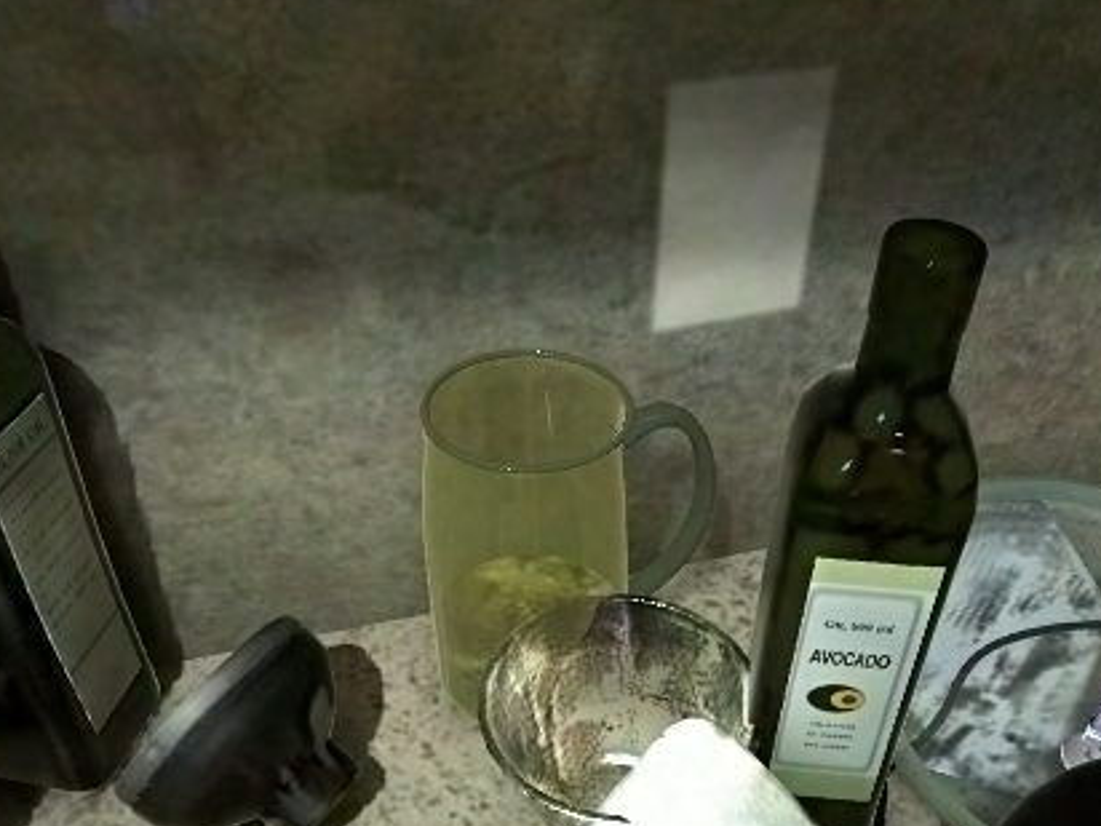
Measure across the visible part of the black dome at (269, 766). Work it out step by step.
Real span ≈ 7.3 cm
Endpoints: (189, 692), (323, 817)
Apparent span = √((323 - 189)² + (817 - 692)²) = 183 px
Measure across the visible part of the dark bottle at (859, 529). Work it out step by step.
Real span ≈ 6.7 cm
Endpoints: (773, 513), (964, 549)
Apparent span = √((964 - 773)² + (549 - 513)²) = 194 px
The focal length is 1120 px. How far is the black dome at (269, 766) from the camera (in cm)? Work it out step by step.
Distance = focal length · real span / apparent span = 1120 · 7.3 / 183 = 44.7 cm
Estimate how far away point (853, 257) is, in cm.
50.3
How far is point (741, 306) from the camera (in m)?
0.500
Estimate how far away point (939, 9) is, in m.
0.438
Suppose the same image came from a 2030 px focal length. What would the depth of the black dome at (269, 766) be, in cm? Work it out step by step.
Distance = focal length · real span / apparent span = 2030 · 7.3 / 183 = 81.0 cm
